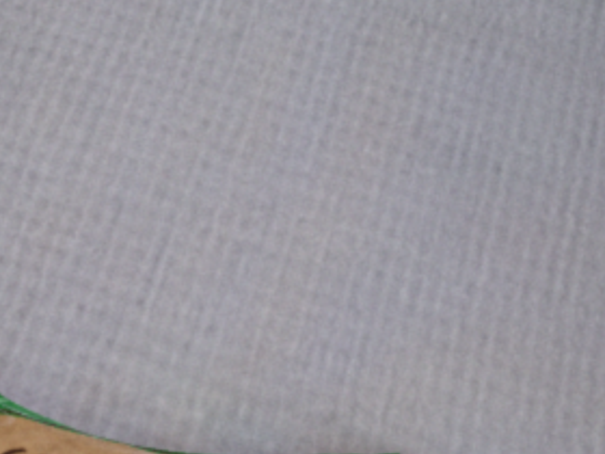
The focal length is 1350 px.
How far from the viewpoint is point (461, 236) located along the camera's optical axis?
1.950 feet

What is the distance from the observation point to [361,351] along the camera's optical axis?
1.818ft

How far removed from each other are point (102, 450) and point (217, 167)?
0.539 feet

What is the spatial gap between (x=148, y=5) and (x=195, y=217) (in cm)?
12.2

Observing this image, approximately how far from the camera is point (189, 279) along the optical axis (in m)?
0.561

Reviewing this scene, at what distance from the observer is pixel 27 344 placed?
0.532m

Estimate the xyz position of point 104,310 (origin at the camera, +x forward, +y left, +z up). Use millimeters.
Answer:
(547, 81, -34)

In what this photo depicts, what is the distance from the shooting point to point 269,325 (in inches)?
21.82

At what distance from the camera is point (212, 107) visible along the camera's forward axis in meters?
0.615

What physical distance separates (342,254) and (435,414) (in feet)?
0.268

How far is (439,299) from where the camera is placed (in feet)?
1.884

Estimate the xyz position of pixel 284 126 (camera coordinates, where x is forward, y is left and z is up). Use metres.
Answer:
(0.615, 0.009, 0.045)

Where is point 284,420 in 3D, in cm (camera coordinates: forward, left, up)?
(53.1, 0.7, -7.6)

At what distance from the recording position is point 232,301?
1.831 ft

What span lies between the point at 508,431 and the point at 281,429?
0.091 m

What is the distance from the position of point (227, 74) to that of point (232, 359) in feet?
0.490

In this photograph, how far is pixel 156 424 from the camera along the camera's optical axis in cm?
52.1
